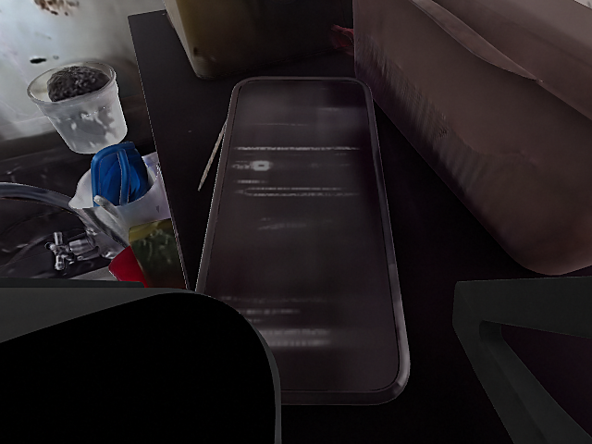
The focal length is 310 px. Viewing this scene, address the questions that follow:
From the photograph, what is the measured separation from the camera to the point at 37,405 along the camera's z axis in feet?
0.061

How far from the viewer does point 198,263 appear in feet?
0.490

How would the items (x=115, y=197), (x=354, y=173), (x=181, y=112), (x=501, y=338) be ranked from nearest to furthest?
(x=501, y=338), (x=354, y=173), (x=181, y=112), (x=115, y=197)

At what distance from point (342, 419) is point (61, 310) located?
118 millimetres

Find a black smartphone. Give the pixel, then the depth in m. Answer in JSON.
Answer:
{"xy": [294, 142], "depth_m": 0.163}

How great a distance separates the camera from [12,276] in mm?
488

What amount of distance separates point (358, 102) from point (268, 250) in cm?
10.2

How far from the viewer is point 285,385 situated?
10.8 centimetres

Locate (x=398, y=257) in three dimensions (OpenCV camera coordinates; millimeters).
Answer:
(49, 17, 147)

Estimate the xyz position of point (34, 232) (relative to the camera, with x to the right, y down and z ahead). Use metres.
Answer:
(-0.378, 0.015, 0.476)

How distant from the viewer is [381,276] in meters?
0.125

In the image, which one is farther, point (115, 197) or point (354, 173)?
point (115, 197)

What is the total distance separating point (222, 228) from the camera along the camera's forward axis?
13.9cm

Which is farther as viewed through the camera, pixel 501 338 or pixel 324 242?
pixel 324 242

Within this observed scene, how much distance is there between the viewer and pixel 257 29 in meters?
0.228

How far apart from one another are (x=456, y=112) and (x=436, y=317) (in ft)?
0.297

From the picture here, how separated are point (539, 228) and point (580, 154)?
0.036 metres

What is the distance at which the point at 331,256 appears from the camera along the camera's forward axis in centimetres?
13.0
